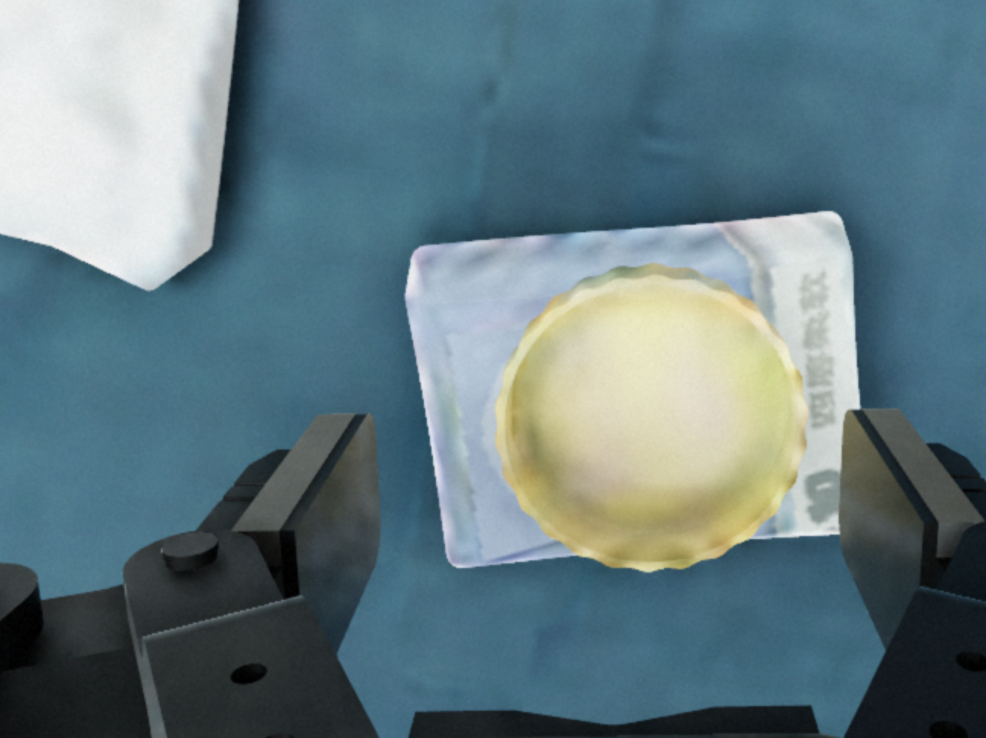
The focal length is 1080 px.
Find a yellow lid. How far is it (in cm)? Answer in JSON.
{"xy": [676, 400], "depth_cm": 17.3}
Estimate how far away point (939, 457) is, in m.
0.140
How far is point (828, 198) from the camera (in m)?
0.192
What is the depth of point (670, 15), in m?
0.184
